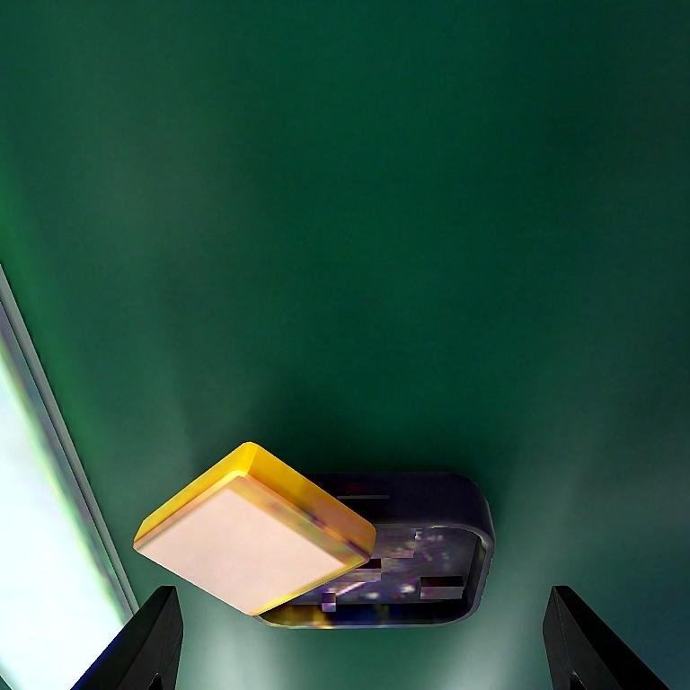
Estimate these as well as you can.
### In the tool frame, what is the left/right and up/down move toward the surface at (485, 274)? In cm, please. Number only. Count right and down as positive.
(+1.8, -7.0)

### Project the fingertip-to-surface at (485, 274) vector onto the approach axis: how long is it? In cm, please. Number only.
0.5

### Before grasping, in my camera's picture, do I need to go up or down to point straight at the surface at (525, 427)?
up

### what sideways move puts the gripper in line with the surface at (440, 670)? In cm, please. Number only. Count right as positive.
+2.5

### Give the lateral move that would center the gripper on the surface at (525, 427). In cm, please. Number only. Positive means right.
+3.0

### How far forward of the tool tip is the surface at (525, 427), along the tool axis? In cm, please. Number only.
1.1

